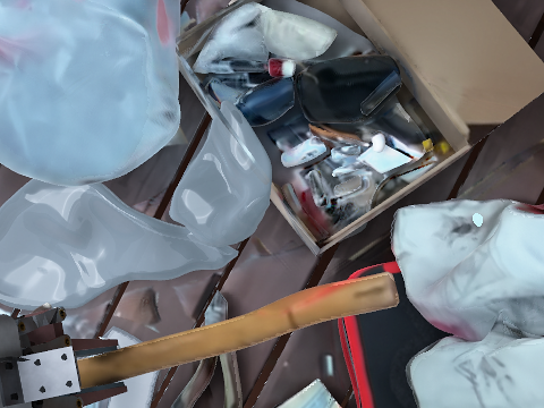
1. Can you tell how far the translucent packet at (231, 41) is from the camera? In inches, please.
43.1 inches
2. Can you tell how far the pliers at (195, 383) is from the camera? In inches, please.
43.5 inches
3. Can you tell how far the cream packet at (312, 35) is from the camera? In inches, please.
42.5 inches
